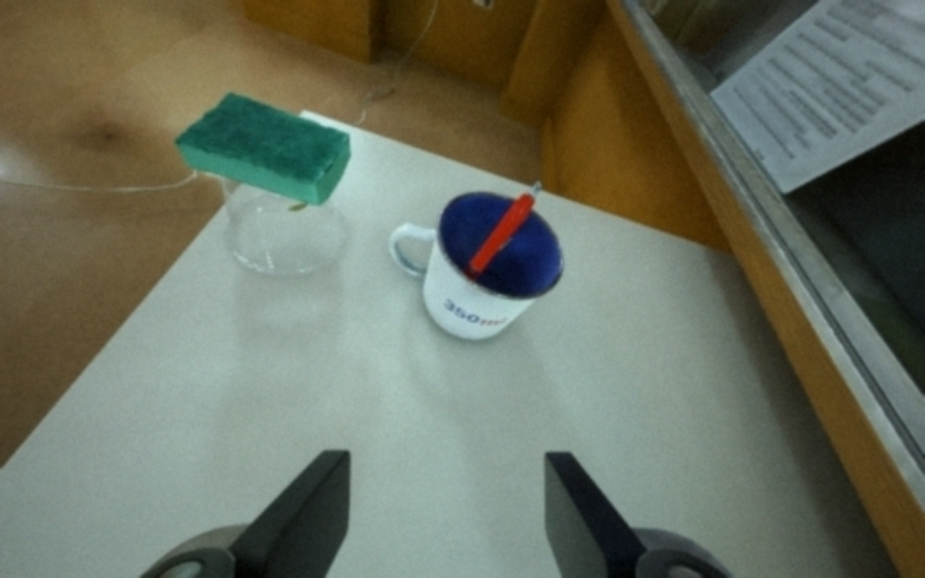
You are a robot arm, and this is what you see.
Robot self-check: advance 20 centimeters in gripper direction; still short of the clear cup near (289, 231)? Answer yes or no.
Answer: No.
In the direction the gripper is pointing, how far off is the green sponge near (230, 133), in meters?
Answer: 0.086 meters.
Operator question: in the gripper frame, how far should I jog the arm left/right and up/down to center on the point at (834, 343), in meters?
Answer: 0.300 meters right; 0.026 meters up.
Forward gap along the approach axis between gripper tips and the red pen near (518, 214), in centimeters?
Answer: 13.8 centimeters.
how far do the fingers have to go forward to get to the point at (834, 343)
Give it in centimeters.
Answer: 15.4 centimeters.
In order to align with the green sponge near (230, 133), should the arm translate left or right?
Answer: Left.
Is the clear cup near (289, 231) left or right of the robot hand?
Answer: Left.
